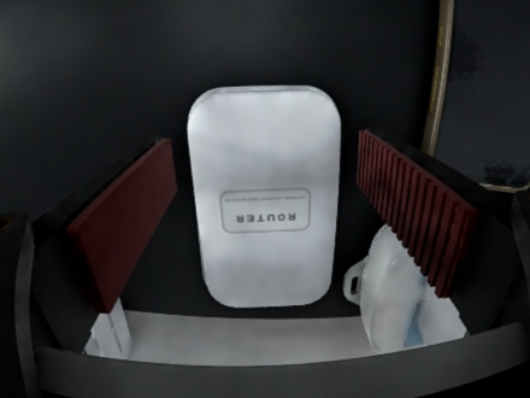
To line the gripper up with the white rounded slab located at (213, 92), it should move 0.021 meters to the left and 0.024 meters up.
The distance from the camera to the phone located at (487, 76) comes out to 0.113 meters.
To be in line with the phone located at (487, 76), the fingertips should slide 0.103 meters to the right.
Measured left/right from the fingertips, the surface at (281, 116) sits 0.006 meters to the right.
The Euclidean distance from the gripper fingertips to the surface at (205, 357) is 0.138 meters.
In the gripper's forward direction, the gap from the tips to the white rounded slab located at (213, 92) measures 0.011 meters.
